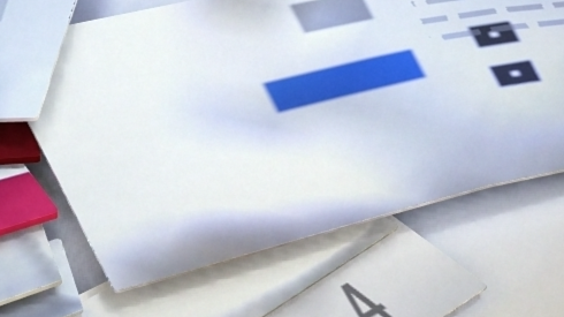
Find the depth of the point at <146, 31>. -> 766 mm
What is the depth value of the point at <521, 312>? -> 736 mm
Distance, the point at <222, 223> to the point at <192, 92>? -> 31 mm
Judging from the image, how far is the point at <521, 312> from the point at <467, 191>? -> 23 mm
Now find how far the point at <172, 24> is from the point at <146, 31>. -> 5 mm
What's the z-distance of the point at <192, 92> from the camera? -> 756 mm
